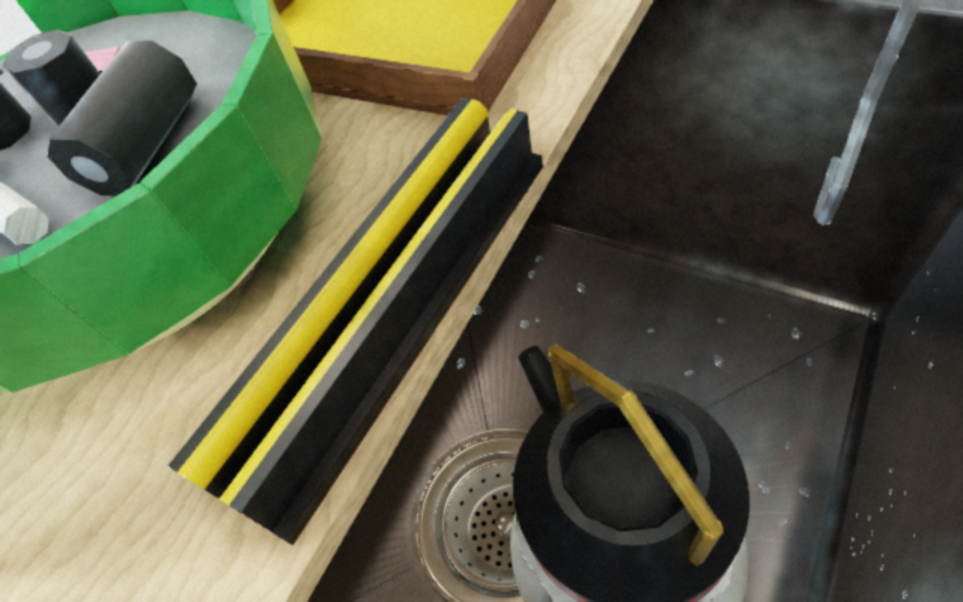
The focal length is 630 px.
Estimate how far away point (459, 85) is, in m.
0.24
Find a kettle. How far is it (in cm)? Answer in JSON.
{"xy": [680, 509], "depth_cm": 24.0}
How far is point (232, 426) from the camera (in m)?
0.16
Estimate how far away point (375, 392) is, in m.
0.18
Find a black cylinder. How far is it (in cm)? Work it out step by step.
Location: (127, 143)
Endpoints: (75, 182), (176, 55)
Apparent span = sqrt((176 - 75)^2 + (182 - 55)^2) = 162 px
Real span: about 4.9 cm
Distance from the camera = focal length * real span / apparent span = 630 * 4.9 / 162 = 19.1 cm
